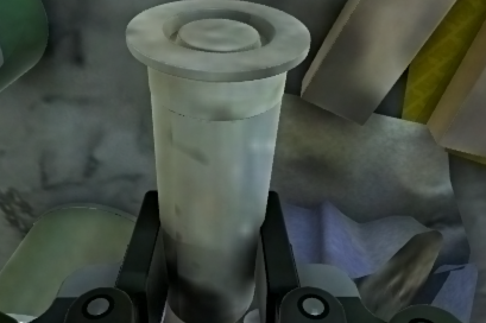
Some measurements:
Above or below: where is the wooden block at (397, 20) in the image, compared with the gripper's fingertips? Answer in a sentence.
The wooden block at (397, 20) appears above the gripper's fingertips in the image.

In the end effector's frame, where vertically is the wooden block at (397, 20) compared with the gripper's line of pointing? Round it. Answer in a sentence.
Move 5 cm up.

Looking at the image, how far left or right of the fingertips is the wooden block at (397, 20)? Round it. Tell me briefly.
Close to 6 cm to the right.

